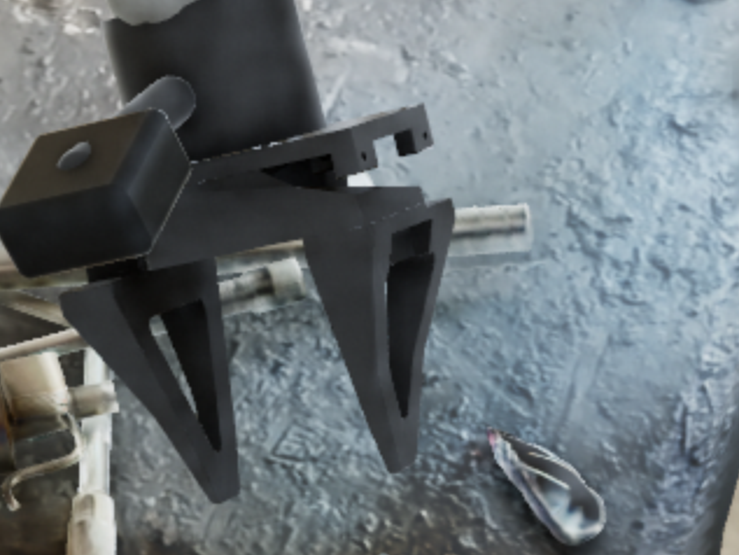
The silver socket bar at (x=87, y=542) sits 1.172 m from the camera.
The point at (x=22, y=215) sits 0.874 m from the camera.
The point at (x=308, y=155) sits 0.924 m from the camera.
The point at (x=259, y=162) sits 0.930 m from the camera.
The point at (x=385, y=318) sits 0.941 m from the camera.
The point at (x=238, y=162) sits 0.933 m from the camera.
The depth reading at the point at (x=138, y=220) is 0.868 m.
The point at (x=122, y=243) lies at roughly 0.871 m from the camera.
